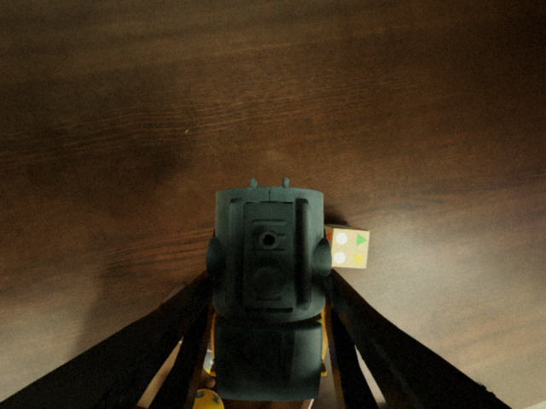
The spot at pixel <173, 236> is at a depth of 11.3in.
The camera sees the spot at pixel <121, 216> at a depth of 11.0in.
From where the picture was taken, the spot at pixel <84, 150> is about 10.7in away.
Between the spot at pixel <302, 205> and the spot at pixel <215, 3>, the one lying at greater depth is the spot at pixel <215, 3>.
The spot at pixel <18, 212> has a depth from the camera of 10.4in.
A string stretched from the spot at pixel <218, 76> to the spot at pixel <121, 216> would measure 9.3in.
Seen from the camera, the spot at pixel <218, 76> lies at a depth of 11.3in.
